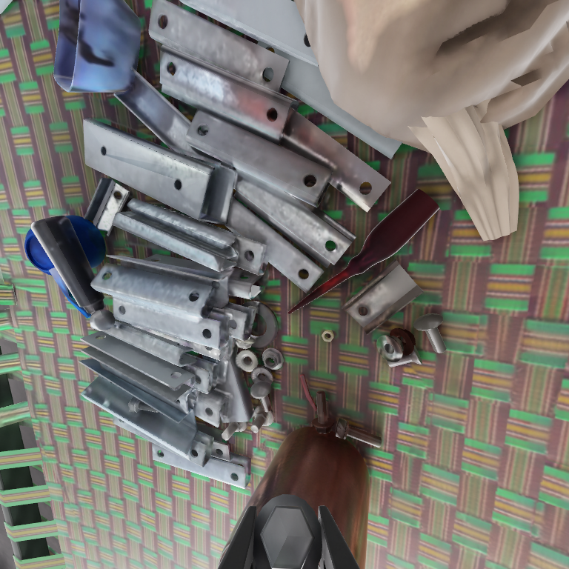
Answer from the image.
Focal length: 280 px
**How far into the scene is the blue container at pixel (101, 30), counting from the camera?**
0.238 m.

**How far into the scene is the small bracket at pixel (373, 296), counting from the camera?**
0.269 m.

**How far into the scene is the loose bolt at pixel (321, 421), counting from the camera?**
0.302 m.

**How far into the scene is the point at (107, 172), counting from the camera?**
0.319 m.

**How far into the scene is the point at (135, 30), counting from the camera?**
0.270 m.

**How far into the scene is the point at (295, 87), counting from the camera?**
0.241 m.

**From the camera, how far is the point at (108, 325)?**
0.315 m.

**Identify whichever of the point at (277, 458) and the point at (120, 379) lies farther from the camera.**
The point at (120, 379).

